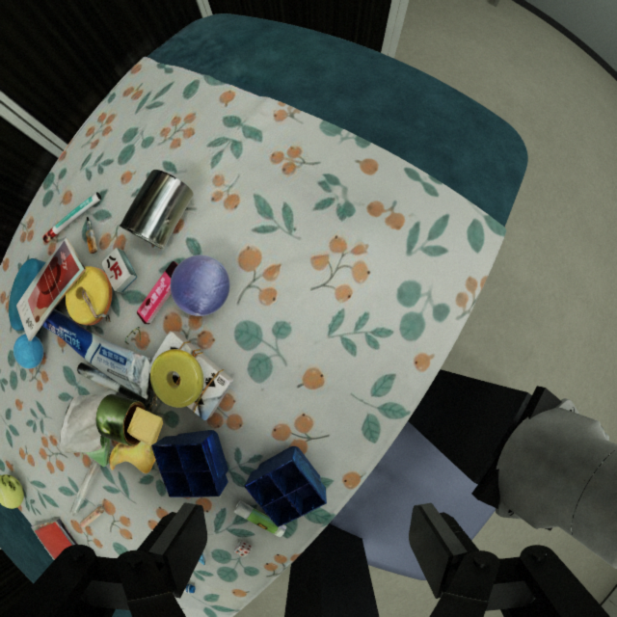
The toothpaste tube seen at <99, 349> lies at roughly 31.4 centimetres from the camera.
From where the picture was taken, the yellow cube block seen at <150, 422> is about 29.8 centimetres away.
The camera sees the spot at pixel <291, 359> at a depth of 33.4 centimetres.
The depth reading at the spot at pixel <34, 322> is 30.6 centimetres.
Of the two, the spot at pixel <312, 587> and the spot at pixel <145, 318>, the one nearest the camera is the spot at pixel <145, 318>.
